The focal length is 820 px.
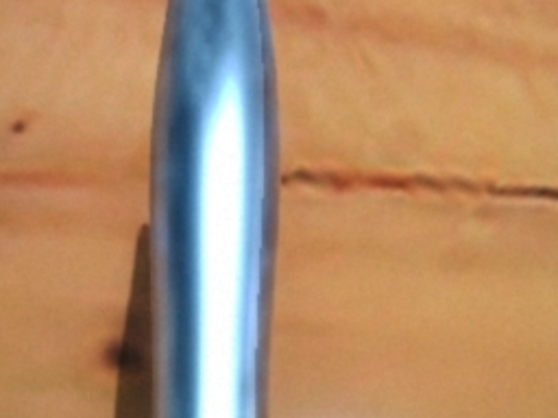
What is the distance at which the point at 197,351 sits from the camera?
11.7 centimetres

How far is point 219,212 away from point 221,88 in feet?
0.072

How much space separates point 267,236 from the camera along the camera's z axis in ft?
0.418

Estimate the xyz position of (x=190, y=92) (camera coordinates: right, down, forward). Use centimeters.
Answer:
(-1.5, -1.9, 13.3)

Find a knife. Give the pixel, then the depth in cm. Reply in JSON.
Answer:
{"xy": [229, 33], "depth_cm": 13.9}

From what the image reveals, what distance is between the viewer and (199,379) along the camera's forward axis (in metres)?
0.116

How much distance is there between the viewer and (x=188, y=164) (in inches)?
5.01

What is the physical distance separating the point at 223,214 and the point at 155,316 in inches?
0.72

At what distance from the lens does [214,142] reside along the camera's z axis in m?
0.129

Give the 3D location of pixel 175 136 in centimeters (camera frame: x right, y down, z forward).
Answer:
(-1.7, -1.2, 13.0)

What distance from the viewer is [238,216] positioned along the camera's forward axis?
125 millimetres

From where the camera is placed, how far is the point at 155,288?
4.93 inches

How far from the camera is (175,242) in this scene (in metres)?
0.124
